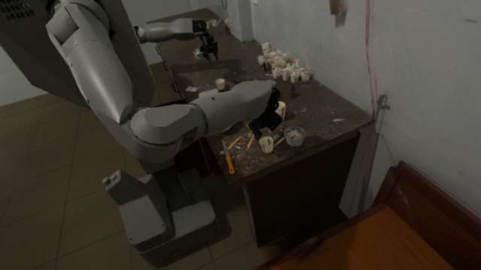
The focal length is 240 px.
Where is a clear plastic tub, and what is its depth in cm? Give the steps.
Pixel: (297, 128)
Edge pixels: (285, 136), (305, 136)
Span in the image = 305 − 285 = 20 px
Physical span ≈ 9.0 cm
Distance = focal length × physical span ÷ span in the image = 240 × 9.0 ÷ 20 = 108.0 cm
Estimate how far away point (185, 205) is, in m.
1.57
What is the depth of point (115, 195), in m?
1.31
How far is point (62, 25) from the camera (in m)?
0.62
